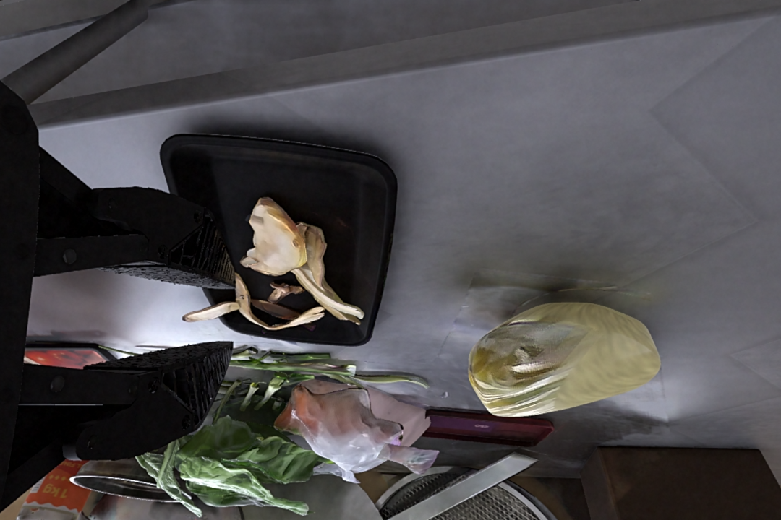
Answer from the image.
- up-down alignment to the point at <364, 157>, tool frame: Up 9cm.
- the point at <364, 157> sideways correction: Right 7cm.
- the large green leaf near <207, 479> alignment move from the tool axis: Left 16cm / down 20cm.
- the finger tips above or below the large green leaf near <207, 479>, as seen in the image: Above.
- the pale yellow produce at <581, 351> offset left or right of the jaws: Right 22cm.
